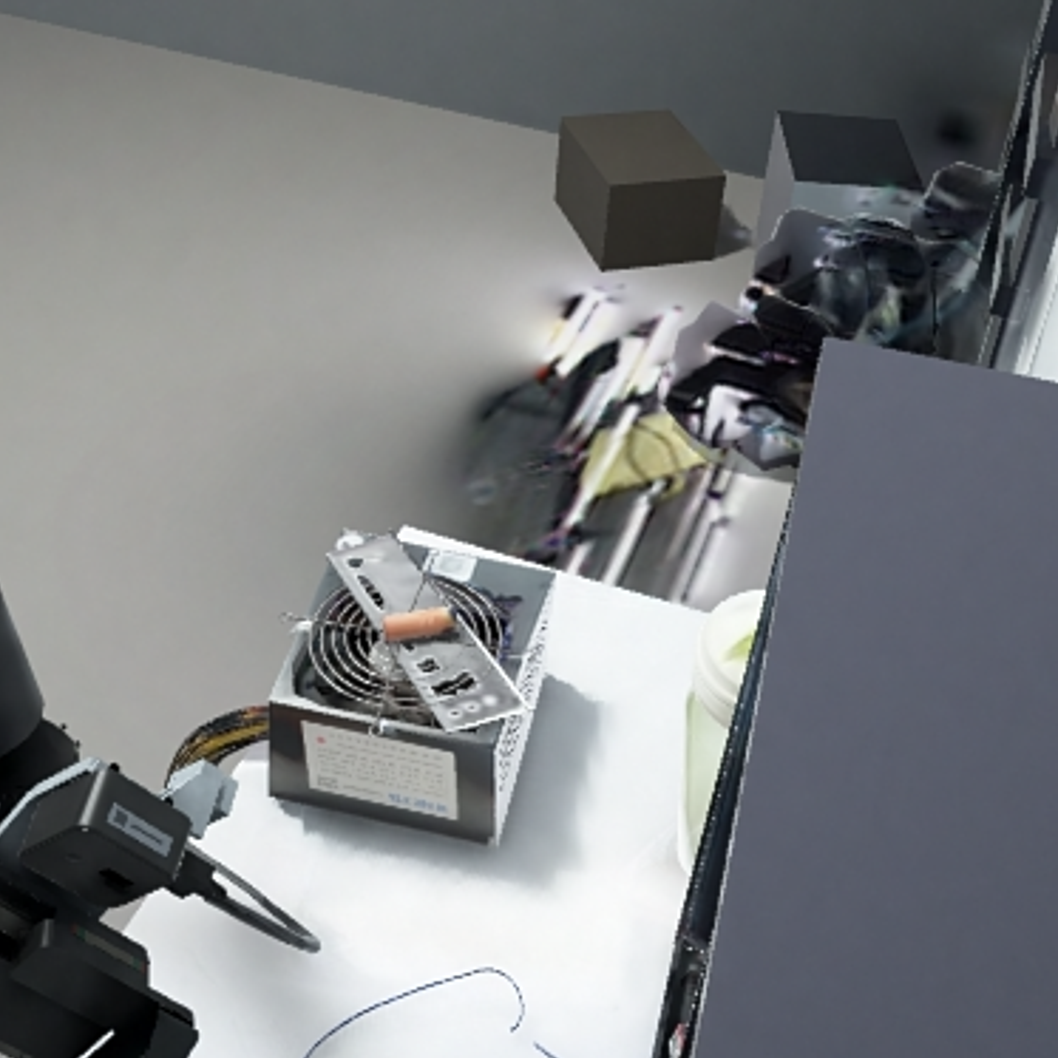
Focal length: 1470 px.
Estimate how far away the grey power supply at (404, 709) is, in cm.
92.2
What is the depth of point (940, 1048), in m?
0.349
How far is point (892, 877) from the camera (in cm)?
38.6
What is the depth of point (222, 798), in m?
0.539
